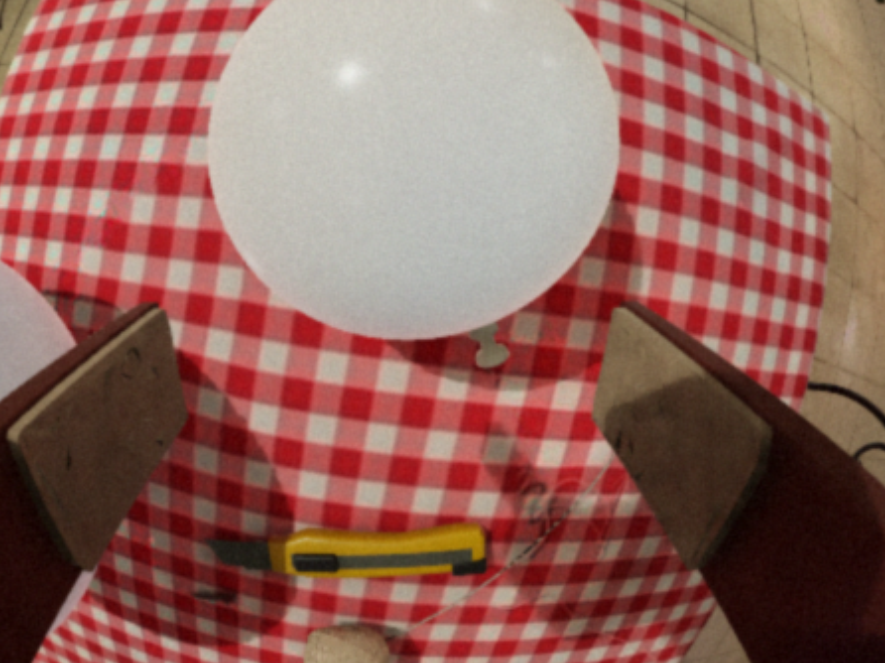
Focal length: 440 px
How far left/right must the TCP travel to sit in line with the yellow utility cutter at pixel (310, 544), in millimetres?
=> left by 47
To get my fingers lined up with the spot at pixel (586, 98), which way and how far do I move sideways, in millimetres?
=> right by 50
Guess how far the yellow utility cutter is from the lens. [millimetres] Just the number.
=> 231
Test item: indicate whether the spot at pixel (612, 132) is located left or right of the gripper.
=> right
